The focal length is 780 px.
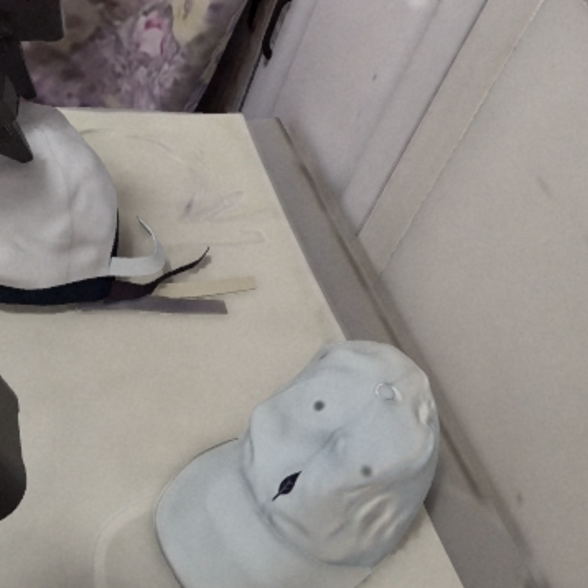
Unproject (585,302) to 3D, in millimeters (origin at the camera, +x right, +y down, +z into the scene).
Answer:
(253, 4, 692)

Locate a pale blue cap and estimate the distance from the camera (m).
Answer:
[247, 514], 0.645 m

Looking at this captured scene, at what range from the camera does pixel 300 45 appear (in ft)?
3.70

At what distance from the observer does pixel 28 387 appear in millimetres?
695

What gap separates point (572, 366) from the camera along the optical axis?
0.71 m

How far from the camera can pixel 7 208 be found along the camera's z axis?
26.18 inches

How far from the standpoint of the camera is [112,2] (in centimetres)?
116.4

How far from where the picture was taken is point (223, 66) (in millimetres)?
1363

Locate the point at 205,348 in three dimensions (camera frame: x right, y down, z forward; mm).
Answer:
(-88, 50, 789)

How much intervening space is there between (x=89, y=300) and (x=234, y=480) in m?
0.23

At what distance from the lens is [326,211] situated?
1.00 metres

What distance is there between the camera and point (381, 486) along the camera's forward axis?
0.64m
